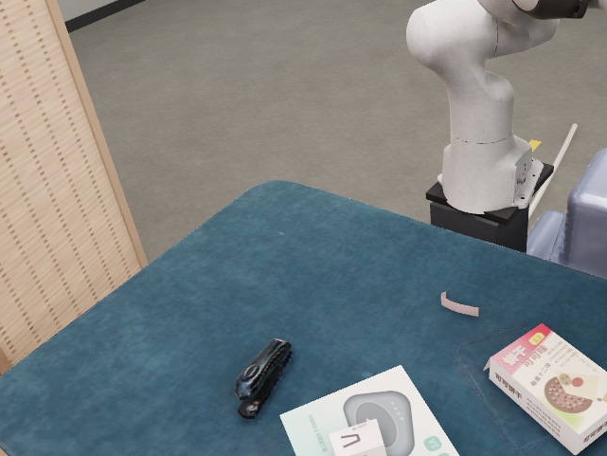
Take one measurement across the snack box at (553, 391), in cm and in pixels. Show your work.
Actual span ≈ 10.7 cm
Edge pixels: (531, 416), (585, 356)
Apparent span = √((585 - 531)² + (416 - 356)²) = 81 px
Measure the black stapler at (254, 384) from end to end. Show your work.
Actual span ≈ 11.5 cm
Edge pixels: (237, 411), (283, 340)
Apparent span = √((283 - 237)² + (411 - 340)²) = 85 px
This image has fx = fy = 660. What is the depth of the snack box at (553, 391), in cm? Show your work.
Distance = focal length · actual span / apparent span = 660 · 10.7 / 81 = 87.2 cm
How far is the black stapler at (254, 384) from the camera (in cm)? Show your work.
Distance = focal length · actual span / apparent span = 660 · 11.5 / 85 = 89.3 cm
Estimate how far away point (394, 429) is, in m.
0.764
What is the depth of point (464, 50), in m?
1.035
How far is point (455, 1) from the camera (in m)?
1.036
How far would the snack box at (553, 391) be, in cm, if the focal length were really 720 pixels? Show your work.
Distance = focal length · actual span / apparent span = 720 · 10.7 / 81 = 95.1 cm
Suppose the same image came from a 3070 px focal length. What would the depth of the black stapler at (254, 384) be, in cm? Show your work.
Distance = focal length · actual span / apparent span = 3070 · 11.5 / 85 = 415.4 cm
